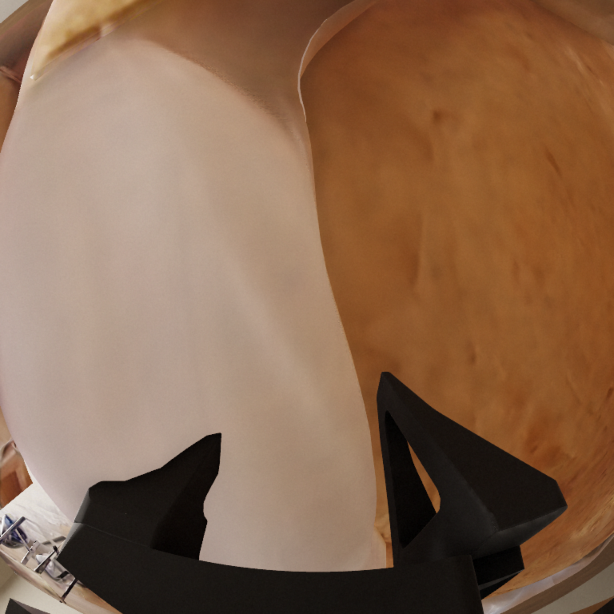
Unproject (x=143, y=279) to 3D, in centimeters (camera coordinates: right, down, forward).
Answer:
(-3.3, -0.6, 5.5)

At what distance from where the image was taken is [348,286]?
131mm

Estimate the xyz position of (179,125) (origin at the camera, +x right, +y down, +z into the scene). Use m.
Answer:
(-0.033, -0.047, 0.064)

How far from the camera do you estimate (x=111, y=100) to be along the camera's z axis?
5.5cm

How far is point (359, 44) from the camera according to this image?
0.379ft

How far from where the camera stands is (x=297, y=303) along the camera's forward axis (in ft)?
0.254

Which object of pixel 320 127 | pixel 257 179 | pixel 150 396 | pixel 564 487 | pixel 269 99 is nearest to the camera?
pixel 150 396

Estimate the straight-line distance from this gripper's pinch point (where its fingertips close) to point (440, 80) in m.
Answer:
0.162

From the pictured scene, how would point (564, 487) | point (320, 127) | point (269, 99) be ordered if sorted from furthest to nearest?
1. point (564, 487)
2. point (320, 127)
3. point (269, 99)

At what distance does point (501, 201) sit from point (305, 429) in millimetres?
138

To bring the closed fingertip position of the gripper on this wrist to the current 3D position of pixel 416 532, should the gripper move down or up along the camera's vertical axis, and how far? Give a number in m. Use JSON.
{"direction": "down", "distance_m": 0.040}

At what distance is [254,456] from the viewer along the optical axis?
0.233 ft

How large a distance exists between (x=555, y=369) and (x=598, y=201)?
111 mm

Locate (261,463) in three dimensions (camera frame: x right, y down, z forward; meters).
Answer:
(-0.012, 0.041, 0.071)

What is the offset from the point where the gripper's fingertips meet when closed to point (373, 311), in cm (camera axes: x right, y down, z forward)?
(2.5, -2.9, 1.9)

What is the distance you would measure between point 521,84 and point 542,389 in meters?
0.182

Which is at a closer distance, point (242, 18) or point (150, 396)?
point (150, 396)

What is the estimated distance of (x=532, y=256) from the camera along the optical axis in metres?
0.126

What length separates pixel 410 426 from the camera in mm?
74

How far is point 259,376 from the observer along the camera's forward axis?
7.4 cm

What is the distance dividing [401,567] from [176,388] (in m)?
0.056

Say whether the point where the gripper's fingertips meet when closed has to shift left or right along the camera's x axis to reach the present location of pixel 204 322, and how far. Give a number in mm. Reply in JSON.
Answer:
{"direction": "left", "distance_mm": 28}

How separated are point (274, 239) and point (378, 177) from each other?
7.6 centimetres

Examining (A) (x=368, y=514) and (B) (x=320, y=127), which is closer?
(A) (x=368, y=514)

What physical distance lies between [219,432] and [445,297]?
11.2 cm

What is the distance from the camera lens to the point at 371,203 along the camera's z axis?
0.415ft
